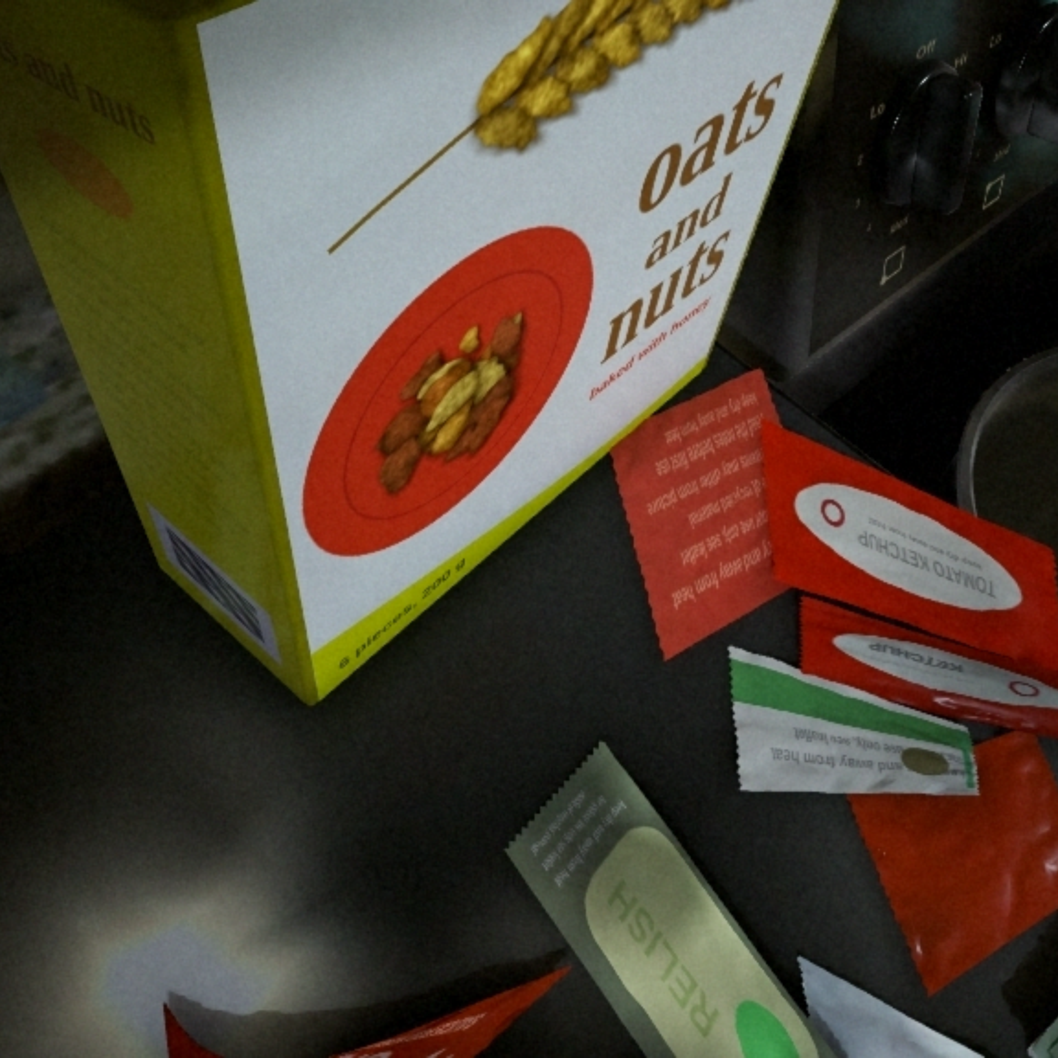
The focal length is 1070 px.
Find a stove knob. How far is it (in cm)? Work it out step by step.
Location: (943, 131)
Endpoints: (911, 201), (938, 61)
Span in the image = √((938 − 911)² + (201 − 61)²) = 143 px
Real span ≈ 4.7 cm
Distance from the camera = focal length × real span ÷ span in the image = 1070 × 4.7 ÷ 143 = 35.2 cm
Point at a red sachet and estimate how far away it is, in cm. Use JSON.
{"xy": [478, 1024], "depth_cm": 18.8}
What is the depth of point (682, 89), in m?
0.17
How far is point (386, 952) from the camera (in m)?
0.20
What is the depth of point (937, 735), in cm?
23.4
